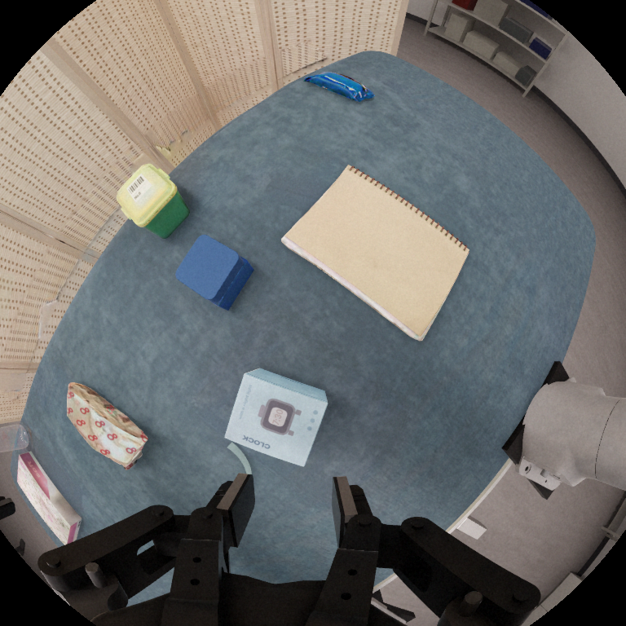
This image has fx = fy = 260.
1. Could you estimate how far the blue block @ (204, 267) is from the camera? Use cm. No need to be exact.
About 26 centimeters.
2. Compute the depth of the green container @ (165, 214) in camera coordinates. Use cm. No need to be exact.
It's roughly 29 centimeters from the lens.
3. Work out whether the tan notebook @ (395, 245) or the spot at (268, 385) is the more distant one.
The tan notebook @ (395, 245), it's more distant.
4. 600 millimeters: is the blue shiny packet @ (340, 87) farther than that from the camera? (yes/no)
no
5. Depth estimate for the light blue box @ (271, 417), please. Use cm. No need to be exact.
It's 23 centimeters away.
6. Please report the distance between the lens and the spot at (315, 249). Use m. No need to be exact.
Roughly 0.31 meters.
